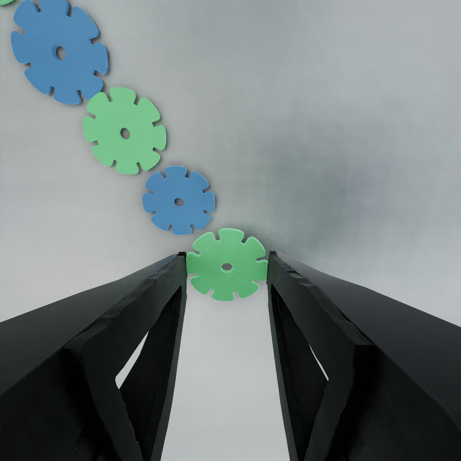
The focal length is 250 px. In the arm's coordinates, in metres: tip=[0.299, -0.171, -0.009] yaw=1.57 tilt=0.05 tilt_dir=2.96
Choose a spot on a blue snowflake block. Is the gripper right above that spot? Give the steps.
Blue snowflake block: at (43, 34)
Spot straight below the gripper: (227, 235)
Gap right in the image ~ -0.064 m
Gap up in the image ~ 0.082 m
Image right, in the arm's axes = (cos(yaw), sin(yaw)) = (cos(1.57), sin(1.57)) = (0.001, 1.000)
Image up, in the arm's axes = (-sin(yaw), cos(yaw)) = (-1.000, 0.001)
Move = gap right * image right + gap up * image up = -0.064 * (0.001, 1.000) + 0.082 * (-1.000, 0.001) = (-0.082, -0.064) m
New position = tip + move = (0.299, -0.171) + (-0.082, -0.064) = (0.217, -0.235) m
Distance to move = sqrt((-0.082)**2 + (-0.064)**2) = 0.104 m
Lined up (within 0.02 m)? 0.104 >= 0.02, so no
